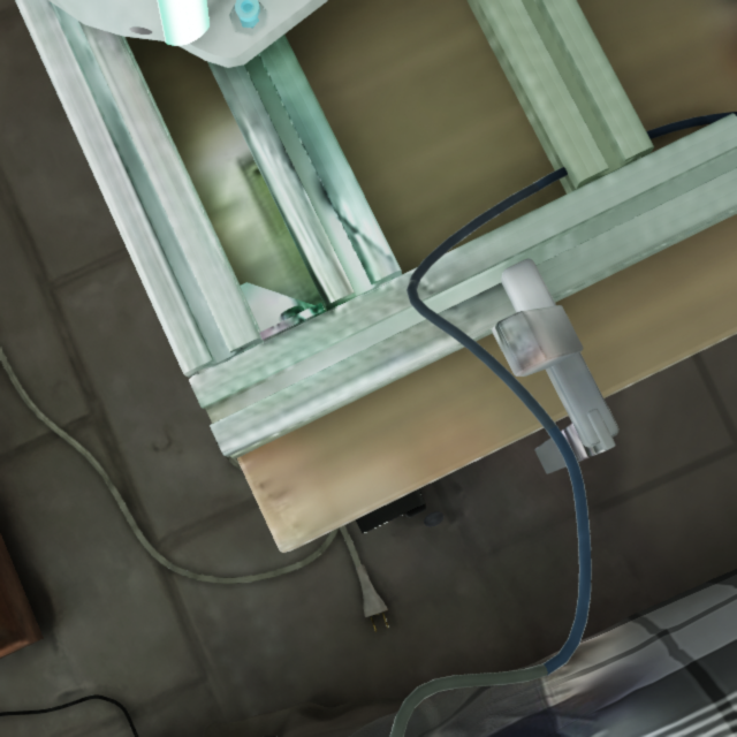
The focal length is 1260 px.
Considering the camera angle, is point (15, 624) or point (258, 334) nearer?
point (258, 334)

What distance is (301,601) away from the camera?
4.259 ft

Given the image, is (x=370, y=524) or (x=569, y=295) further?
(x=370, y=524)

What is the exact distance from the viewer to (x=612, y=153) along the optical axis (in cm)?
57.9

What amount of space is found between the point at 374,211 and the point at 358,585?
75.3 centimetres

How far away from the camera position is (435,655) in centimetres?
128.6

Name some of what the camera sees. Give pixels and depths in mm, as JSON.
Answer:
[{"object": "power cord", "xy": [371, 601], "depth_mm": 1282}]

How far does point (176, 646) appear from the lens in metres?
1.30

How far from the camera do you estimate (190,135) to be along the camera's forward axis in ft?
2.02

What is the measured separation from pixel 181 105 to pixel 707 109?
256mm

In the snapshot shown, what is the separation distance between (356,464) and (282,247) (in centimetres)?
11.1

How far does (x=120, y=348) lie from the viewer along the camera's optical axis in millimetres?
1339

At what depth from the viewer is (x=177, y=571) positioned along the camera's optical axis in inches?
51.30

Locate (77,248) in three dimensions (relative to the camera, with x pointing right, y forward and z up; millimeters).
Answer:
(-313, 1354, 130)

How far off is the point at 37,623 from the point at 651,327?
861 mm

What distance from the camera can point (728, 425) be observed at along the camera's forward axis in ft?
4.26

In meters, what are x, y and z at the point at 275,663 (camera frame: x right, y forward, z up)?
(-0.095, 1.292, -0.303)

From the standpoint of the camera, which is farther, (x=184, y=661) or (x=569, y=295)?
(x=184, y=661)
